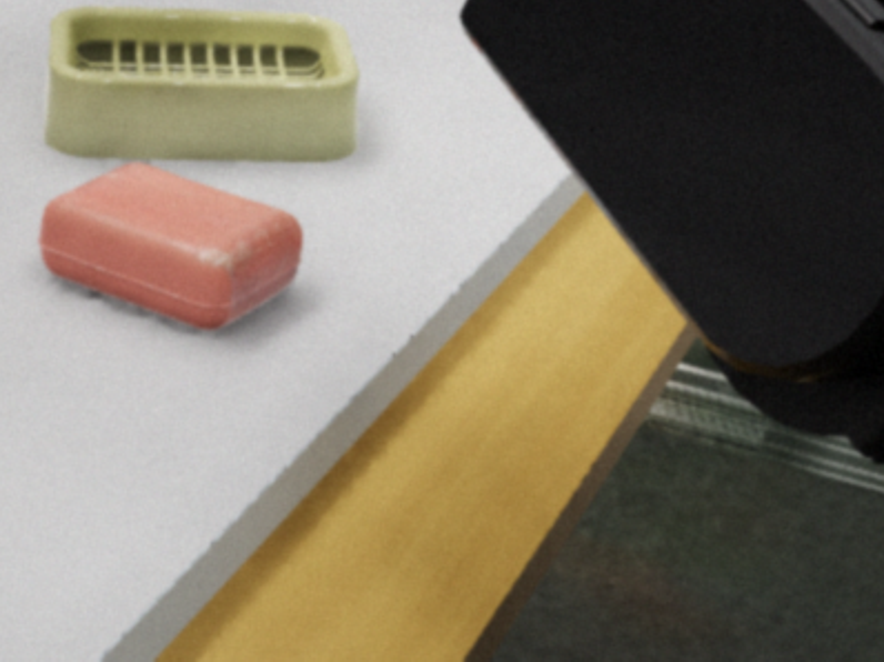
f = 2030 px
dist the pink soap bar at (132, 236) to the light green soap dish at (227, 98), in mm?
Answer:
Approx. 134 mm.
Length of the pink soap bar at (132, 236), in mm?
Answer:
Approx. 85 mm.
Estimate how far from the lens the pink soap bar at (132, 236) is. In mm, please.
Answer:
Approx. 675 mm.
